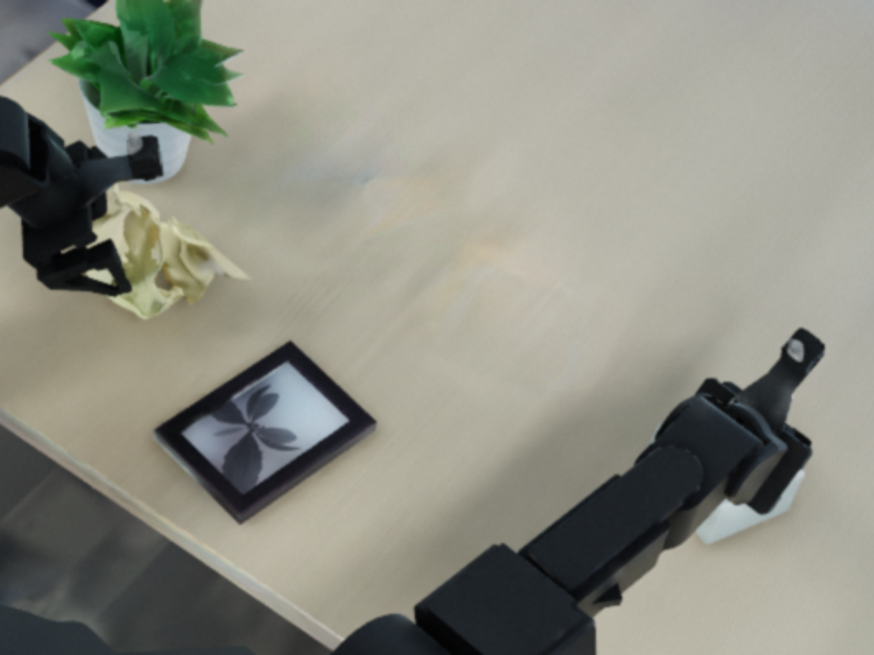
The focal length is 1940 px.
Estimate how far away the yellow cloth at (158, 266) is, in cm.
171.2
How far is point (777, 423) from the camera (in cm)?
151.4
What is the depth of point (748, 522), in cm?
167.4
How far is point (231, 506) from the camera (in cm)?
160.6
